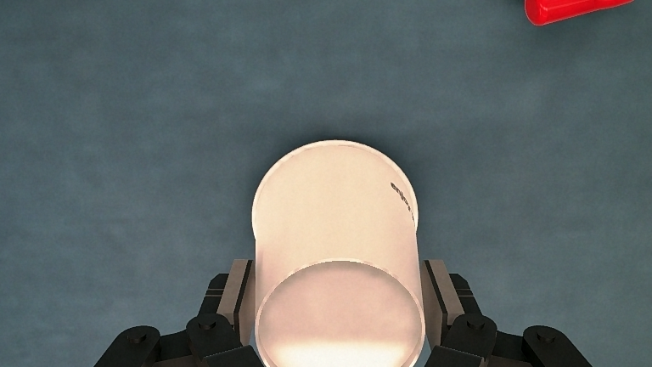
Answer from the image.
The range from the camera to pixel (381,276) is 18.4cm.
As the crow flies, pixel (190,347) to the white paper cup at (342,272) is 5.0cm.
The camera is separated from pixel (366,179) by 22.7cm.
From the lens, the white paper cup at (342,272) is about 18.3cm away.
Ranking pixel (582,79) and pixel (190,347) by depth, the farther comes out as pixel (582,79).
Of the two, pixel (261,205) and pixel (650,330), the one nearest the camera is pixel (261,205).
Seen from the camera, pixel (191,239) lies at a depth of 27.4cm.
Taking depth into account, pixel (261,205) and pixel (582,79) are 14.4cm apart.
